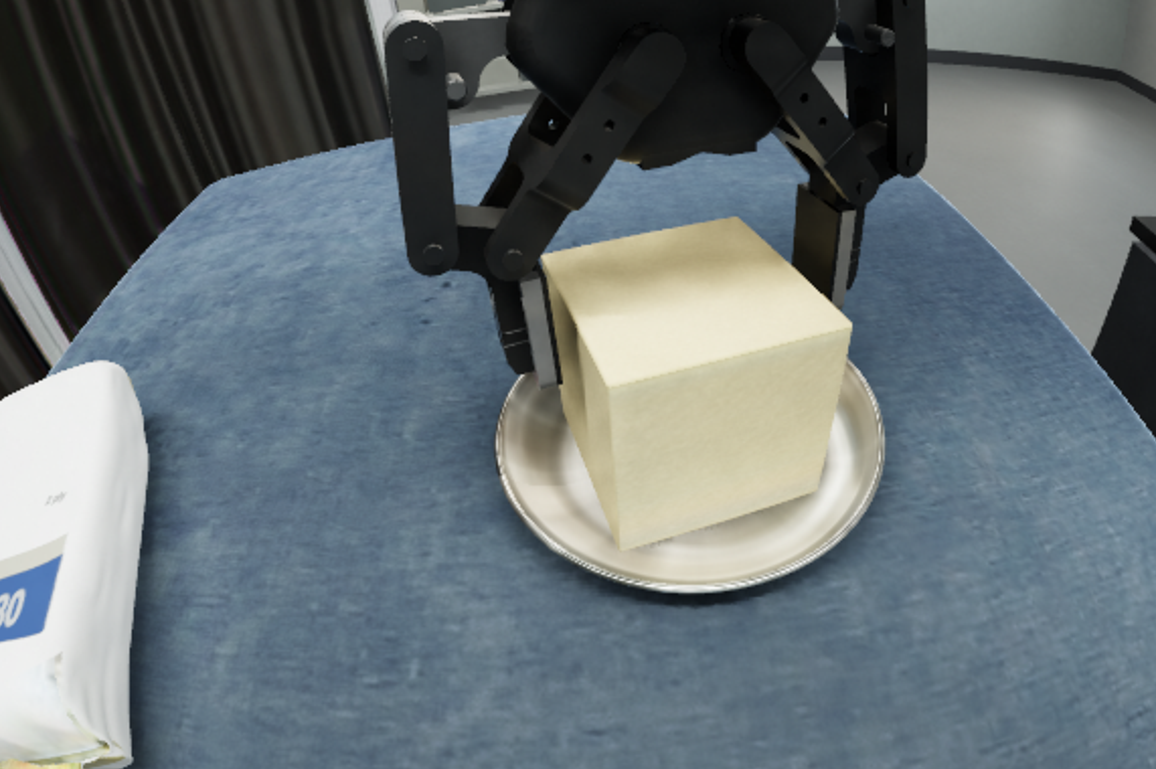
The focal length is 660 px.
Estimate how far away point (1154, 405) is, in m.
0.300
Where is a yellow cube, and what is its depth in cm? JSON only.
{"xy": [715, 389], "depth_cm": 16.5}
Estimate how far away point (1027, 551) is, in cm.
17.6
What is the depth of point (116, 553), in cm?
19.4
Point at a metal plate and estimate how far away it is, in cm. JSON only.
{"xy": [557, 494], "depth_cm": 22.2}
